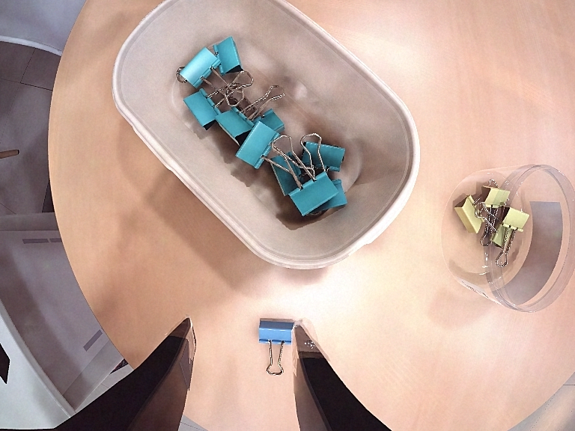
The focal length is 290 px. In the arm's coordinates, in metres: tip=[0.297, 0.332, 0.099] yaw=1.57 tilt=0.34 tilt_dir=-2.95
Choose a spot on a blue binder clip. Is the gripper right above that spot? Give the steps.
Blue binder clip: pixel (285, 329)
Spot straight below the gripper: (262, 270)
Error right in the picture ≈ 0.018 m
Error up in the picture ≈ -0.039 m
Picture right, in the arm's axes = (cos(yaw), sin(yaw)) = (cos(1.57), sin(1.57)) = (0.001, 1.000)
Picture up, in the arm's axes = (-sin(yaw), cos(yaw)) = (-1.000, 0.001)
Move = error right × picture right + error up × picture up = 0.018 × (0.001, 1.000) + (-0.039) × (-1.000, 0.001) = (0.039, 0.018) m
Target = tip + move = (0.297, 0.332) + (0.039, 0.018) = (0.336, 0.350) m
Length of the move = √(0.039² + 0.018²) = 0.043 m
Lined up (within 0.02 m)? 0.043 ≥ 0.02, so no
